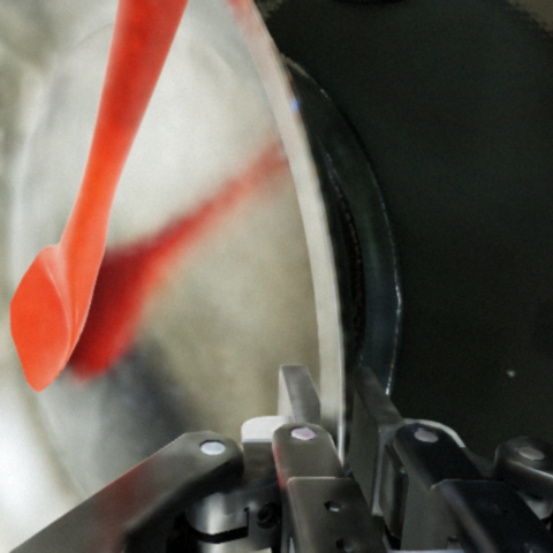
Q: Are my fingertips within 0.13m of the red utensil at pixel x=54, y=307?
A: nope
